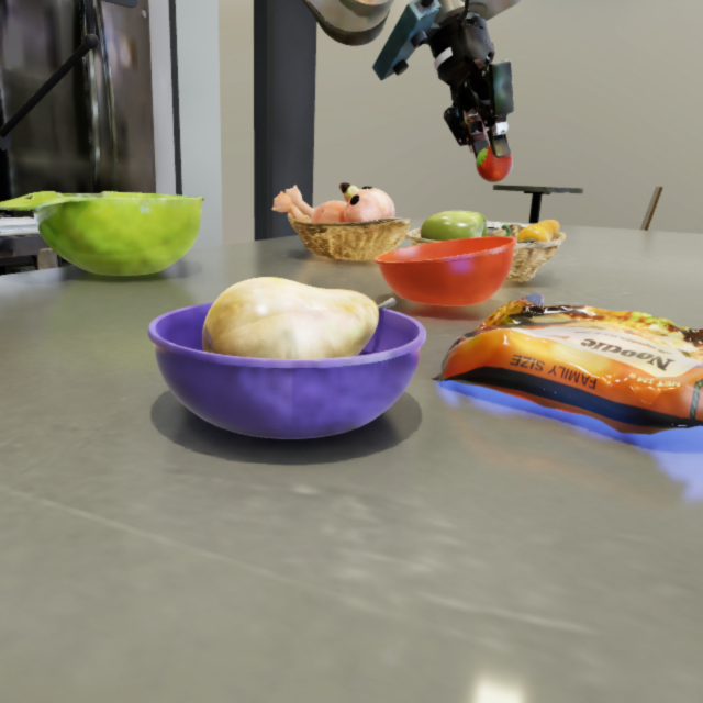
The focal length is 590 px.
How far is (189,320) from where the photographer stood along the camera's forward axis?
1.080ft

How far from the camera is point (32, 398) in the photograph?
0.309 meters

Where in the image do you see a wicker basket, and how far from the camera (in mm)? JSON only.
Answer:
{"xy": [343, 234], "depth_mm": 851}

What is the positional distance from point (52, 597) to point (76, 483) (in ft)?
0.219

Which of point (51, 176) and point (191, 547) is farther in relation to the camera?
point (51, 176)

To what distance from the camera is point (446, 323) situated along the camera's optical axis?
52.0 centimetres

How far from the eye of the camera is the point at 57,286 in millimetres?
610

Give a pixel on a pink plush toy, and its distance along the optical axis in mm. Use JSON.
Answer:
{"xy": [380, 207], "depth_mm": 829}

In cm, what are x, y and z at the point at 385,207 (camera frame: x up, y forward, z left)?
(20.4, 83.2, -4.7)

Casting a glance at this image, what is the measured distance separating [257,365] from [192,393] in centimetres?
4.0

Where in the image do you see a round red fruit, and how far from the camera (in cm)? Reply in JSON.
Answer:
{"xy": [489, 166], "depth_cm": 73.9}

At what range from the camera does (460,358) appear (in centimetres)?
34.6

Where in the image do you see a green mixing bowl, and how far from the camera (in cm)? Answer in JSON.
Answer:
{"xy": [86, 219], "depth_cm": 60.8}

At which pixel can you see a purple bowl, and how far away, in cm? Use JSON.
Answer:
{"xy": [246, 405], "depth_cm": 24.6}

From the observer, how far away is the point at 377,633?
15.8 cm

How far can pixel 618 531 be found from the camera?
0.211 meters

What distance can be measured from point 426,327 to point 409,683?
37.5cm

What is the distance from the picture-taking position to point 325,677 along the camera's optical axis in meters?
0.143

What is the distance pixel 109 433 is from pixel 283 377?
9.5cm

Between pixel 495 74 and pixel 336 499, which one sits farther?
pixel 495 74

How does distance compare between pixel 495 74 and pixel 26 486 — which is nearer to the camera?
pixel 26 486

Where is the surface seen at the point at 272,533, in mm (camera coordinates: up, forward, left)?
(-62, 200, 27)
